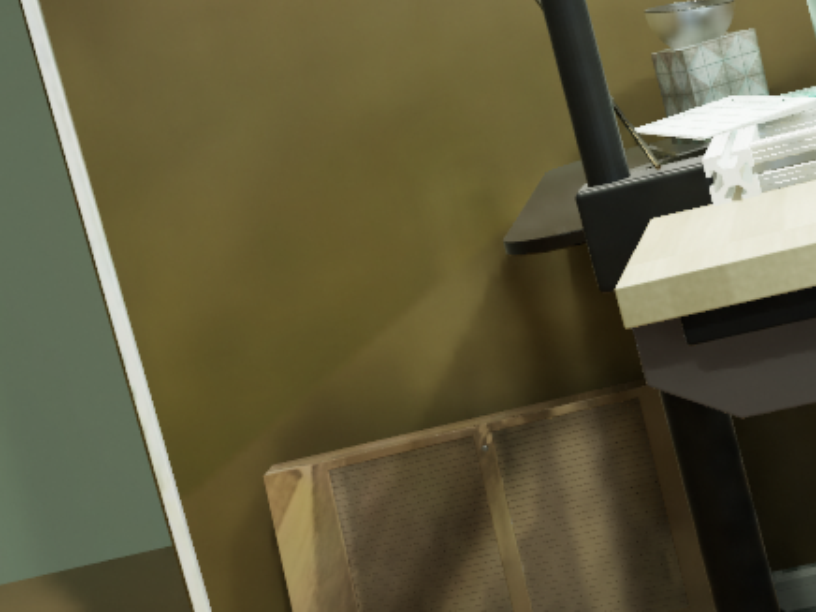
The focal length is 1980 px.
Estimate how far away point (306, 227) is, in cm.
290.6
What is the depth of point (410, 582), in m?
2.847
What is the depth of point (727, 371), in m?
1.306
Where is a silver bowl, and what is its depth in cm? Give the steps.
Position in the image: (670, 19)
Endpoints: (651, 30), (733, 16)
Size in pixels = sqrt((733 - 651)^2 + (30 - 16)^2) = 83 px
Actual size ≈ 11.0 cm
Depth = focal length * actual size / size in pixels = 1980 * 11.0 / 83 = 262.4 cm
